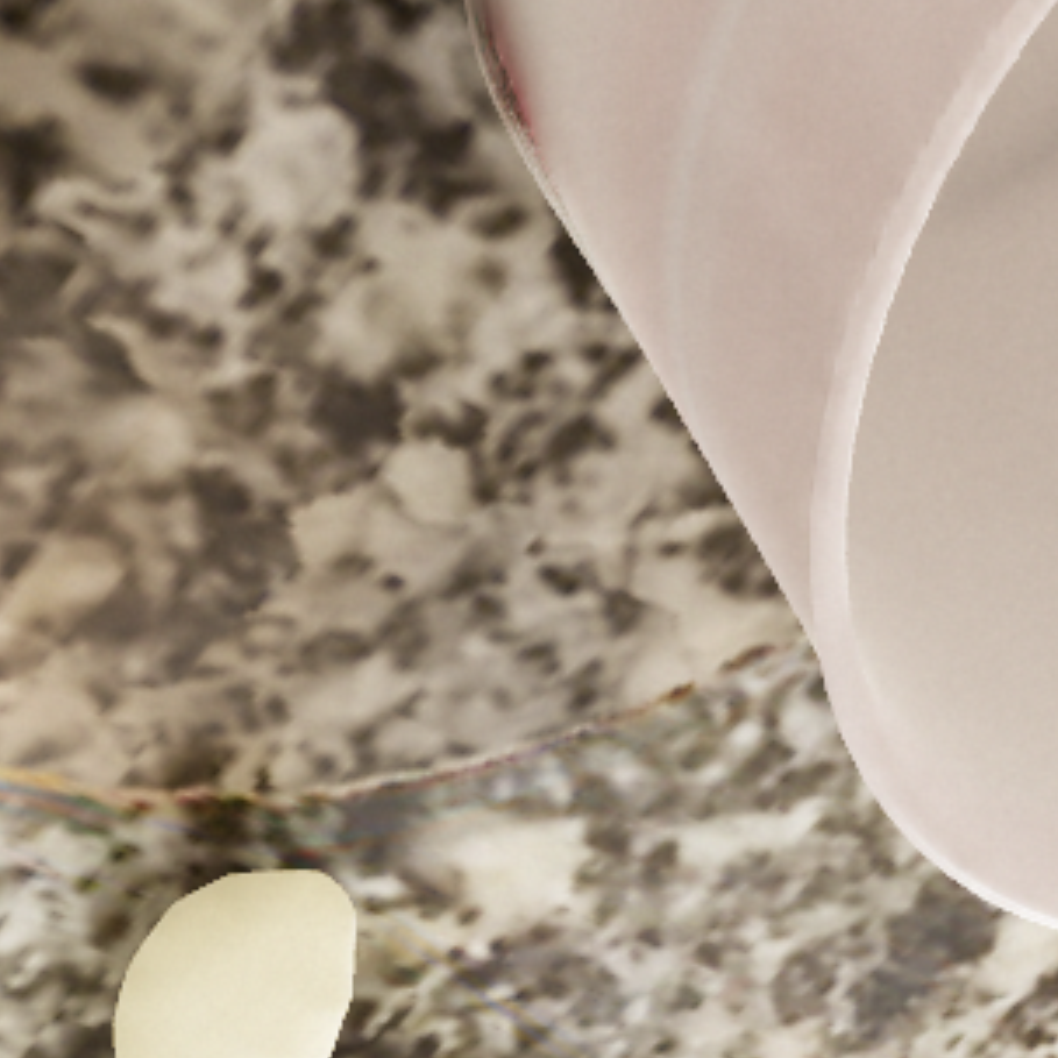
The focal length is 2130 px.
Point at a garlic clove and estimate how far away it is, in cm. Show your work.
Pixel: (232, 951)
Edges: (116, 1010), (345, 1010)
Size in the image = 345 − 116 = 229 px
True size ≈ 2.5 cm
Distance from the camera = focal length × true size ÷ size in the image = 2130 × 2.5 ÷ 229 = 23.3 cm
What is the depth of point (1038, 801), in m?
0.150
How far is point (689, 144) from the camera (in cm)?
13.6
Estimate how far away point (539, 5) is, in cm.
16.4
